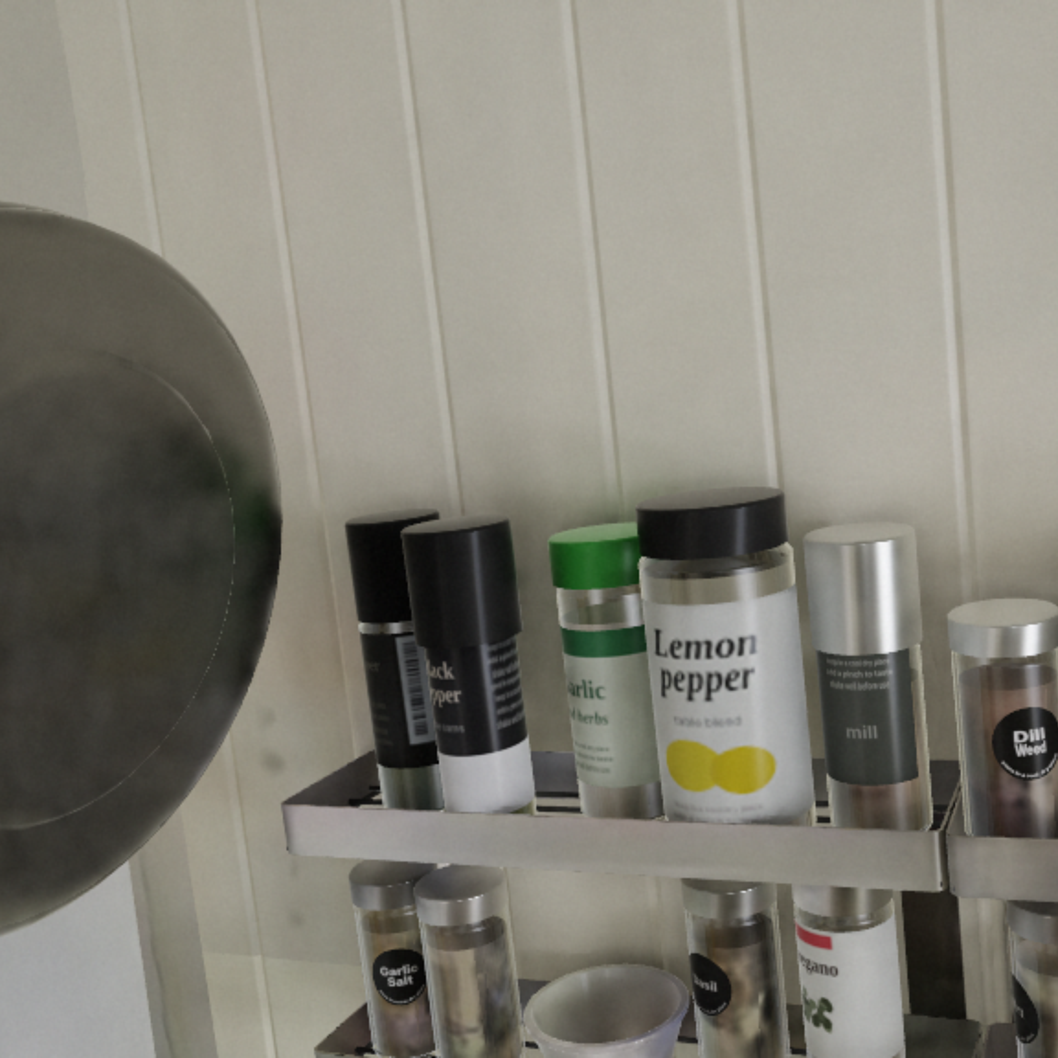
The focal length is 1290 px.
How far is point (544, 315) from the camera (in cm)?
61.2
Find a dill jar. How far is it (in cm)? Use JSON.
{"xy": [994, 643], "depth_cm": 49.3}
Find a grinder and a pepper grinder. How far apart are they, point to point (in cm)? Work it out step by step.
Grinder: at (851, 658), depth ≈ 52.1 cm
Pepper grinder: at (482, 652), depth ≈ 56.1 cm
Difference across the image ≈ 15.5 cm
Depth difference = 56.1 - 52.1 = 4.0 cm
Distance = √(difference across the image² + depth difference²) = √(15.5² + 4.0²) = 16.0 cm
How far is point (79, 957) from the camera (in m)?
0.642
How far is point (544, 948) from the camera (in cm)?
67.1
